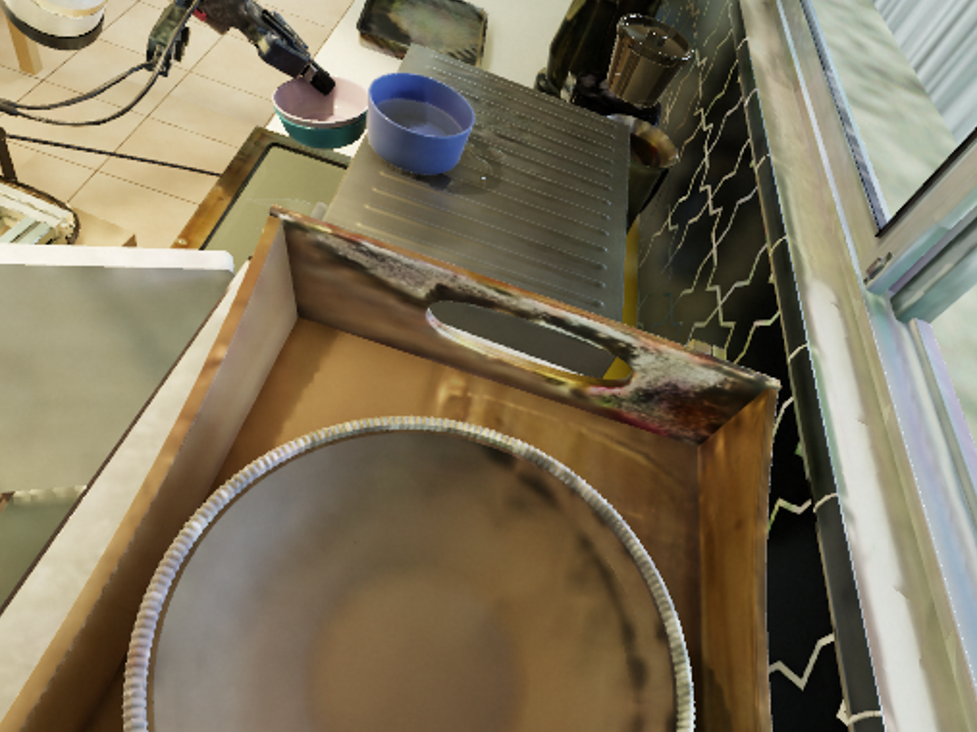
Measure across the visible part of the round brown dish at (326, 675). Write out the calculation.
Real span: about 24.5 cm
Edges: (123, 706), (693, 706)
Span in pixels = 693 - 123 = 570 px
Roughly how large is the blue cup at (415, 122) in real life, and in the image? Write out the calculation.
Real span: about 9.9 cm
Edges: (368, 107), (467, 140)
Span in pixels = sqrt((467 - 368)^2 + (140 - 107)^2) = 104 px
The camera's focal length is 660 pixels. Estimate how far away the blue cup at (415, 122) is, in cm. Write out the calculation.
Distance = focal length * real span / span in pixels = 660 * 9.9 / 104 = 62.8 cm
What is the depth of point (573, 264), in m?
0.67
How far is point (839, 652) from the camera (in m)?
0.43
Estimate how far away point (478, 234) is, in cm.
65.0
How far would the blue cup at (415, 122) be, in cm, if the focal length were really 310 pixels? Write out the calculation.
Distance = focal length * real span / span in pixels = 310 * 9.9 / 104 = 29.5 cm
